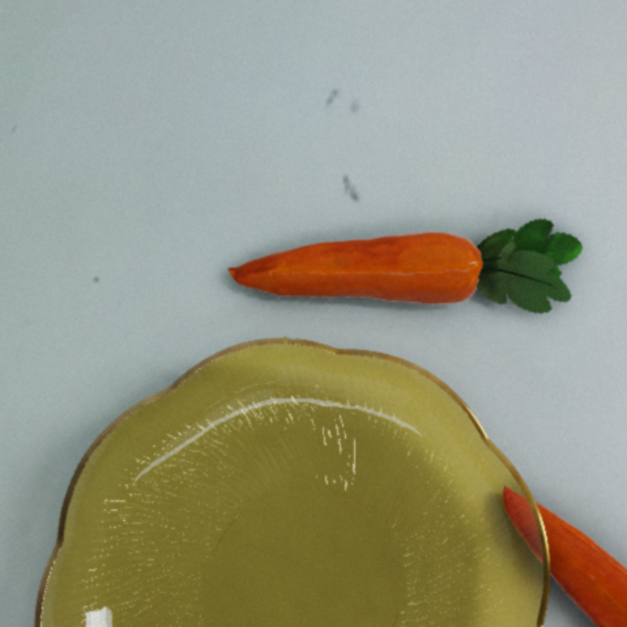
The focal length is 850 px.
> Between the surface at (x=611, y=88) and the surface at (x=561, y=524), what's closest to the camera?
The surface at (x=561, y=524)
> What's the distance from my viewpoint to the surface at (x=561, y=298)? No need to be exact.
47 cm
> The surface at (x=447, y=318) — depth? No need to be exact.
49 cm
